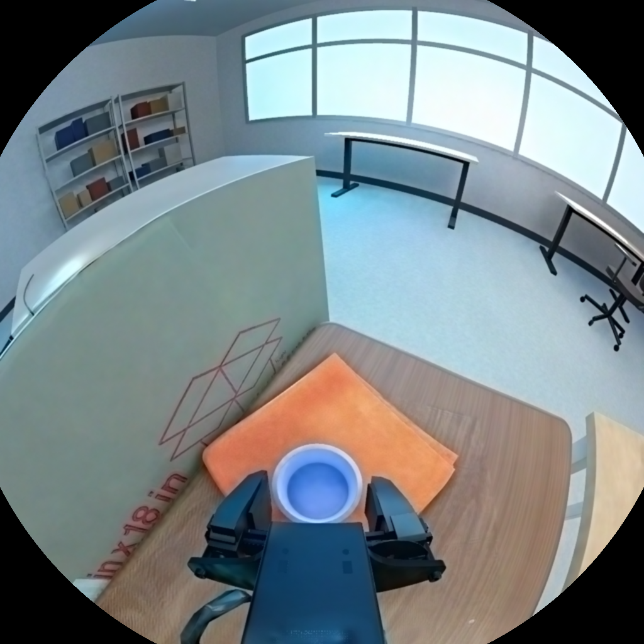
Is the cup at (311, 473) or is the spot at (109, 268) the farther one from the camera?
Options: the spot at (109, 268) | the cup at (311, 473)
the cup at (311, 473)
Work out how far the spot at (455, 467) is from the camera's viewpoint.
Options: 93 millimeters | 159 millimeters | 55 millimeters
159 millimeters
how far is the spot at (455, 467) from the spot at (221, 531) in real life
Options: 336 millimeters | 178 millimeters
178 millimeters
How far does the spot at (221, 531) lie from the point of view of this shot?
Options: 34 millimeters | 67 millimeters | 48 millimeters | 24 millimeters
67 millimeters
